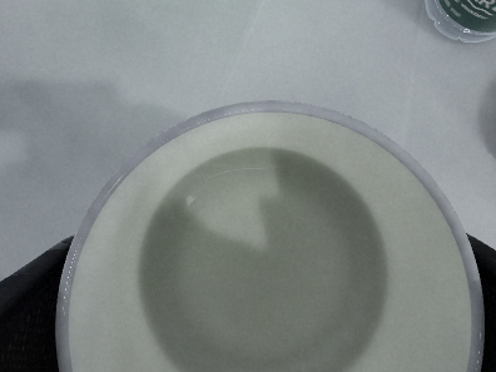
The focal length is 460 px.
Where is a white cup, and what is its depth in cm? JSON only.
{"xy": [271, 239], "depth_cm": 17.2}
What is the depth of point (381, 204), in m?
0.140
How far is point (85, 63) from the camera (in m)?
0.305
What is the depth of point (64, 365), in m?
0.085
